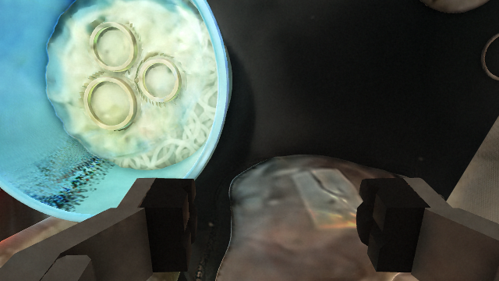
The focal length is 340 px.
- the small onion ring seen at x=172, y=66 distance to camera: 25 cm.
- the onion ring seen at x=125, y=65 offset from gripper (L/R): 10 cm left.
- forward fingertip travel left to the onion ring seen at x=125, y=65: 17 cm.
- the thin ring seen at x=494, y=76 along-axis offset from the gripper tips: 19 cm.
- fingertips to the large onion ring seen at x=119, y=82: 20 cm.
- wrist-cam gripper alignment to the thin ring seen at x=494, y=76: 19 cm right, 0 cm up.
- the small onion ring seen at x=172, y=66 lateral offset from jaws: 6 cm left.
- TCP lateral offset to pixel x=161, y=24: 7 cm left.
